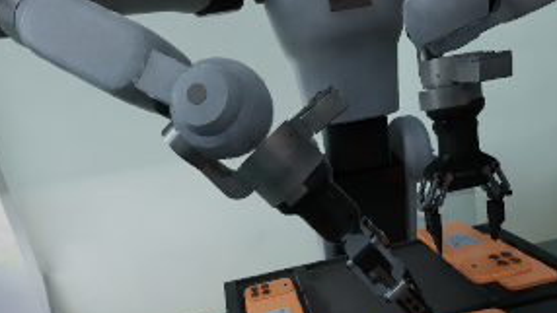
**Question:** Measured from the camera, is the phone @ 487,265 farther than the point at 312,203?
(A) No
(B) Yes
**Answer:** B

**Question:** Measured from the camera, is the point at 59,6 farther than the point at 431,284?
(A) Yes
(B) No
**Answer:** B

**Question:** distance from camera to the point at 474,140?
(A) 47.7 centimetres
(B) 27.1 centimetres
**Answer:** A

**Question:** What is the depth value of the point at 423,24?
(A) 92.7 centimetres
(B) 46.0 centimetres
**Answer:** B

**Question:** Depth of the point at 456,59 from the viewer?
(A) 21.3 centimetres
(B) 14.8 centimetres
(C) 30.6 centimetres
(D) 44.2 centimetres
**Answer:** D

